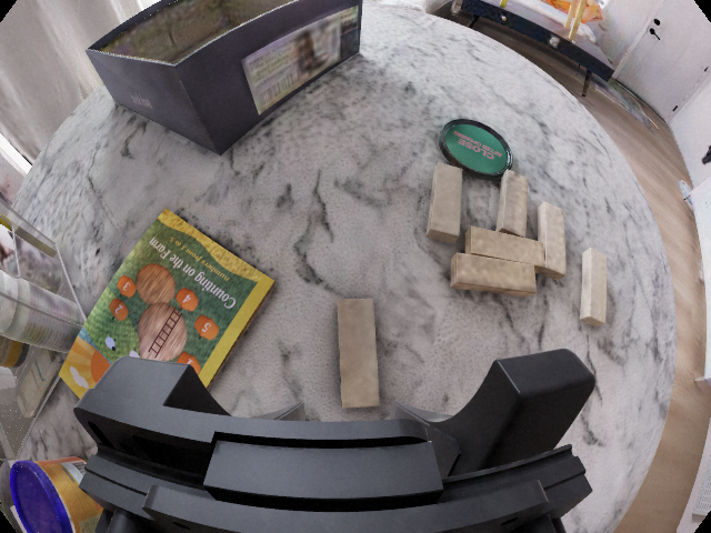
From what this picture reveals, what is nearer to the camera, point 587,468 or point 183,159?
point 587,468

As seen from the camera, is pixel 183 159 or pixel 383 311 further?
pixel 183 159

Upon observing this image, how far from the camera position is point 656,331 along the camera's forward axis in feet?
0.71

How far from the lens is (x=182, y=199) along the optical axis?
251mm

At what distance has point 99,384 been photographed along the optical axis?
0.04 m

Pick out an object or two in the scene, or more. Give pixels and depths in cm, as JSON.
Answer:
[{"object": "wooden block", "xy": [356, 366], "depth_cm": 19.0}, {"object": "green round lid", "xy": [490, 149], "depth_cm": 28.4}]

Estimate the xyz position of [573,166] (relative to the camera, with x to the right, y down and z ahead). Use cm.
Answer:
(28.2, -13.0, 29.6)

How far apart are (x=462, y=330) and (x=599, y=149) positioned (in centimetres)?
38.0

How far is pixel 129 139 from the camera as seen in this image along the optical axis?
0.28 metres

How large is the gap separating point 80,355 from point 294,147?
0.28 m

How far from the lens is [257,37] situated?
0.20 meters

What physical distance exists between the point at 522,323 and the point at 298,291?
18.7 cm

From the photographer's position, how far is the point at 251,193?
0.25 metres

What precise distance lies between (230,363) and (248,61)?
26.2 cm

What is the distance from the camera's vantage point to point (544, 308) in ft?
0.74

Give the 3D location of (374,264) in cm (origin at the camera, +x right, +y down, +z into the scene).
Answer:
(1.5, -0.1, 23.4)

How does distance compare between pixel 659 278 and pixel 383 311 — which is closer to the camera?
pixel 383 311

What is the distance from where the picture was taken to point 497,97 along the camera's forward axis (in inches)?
13.11
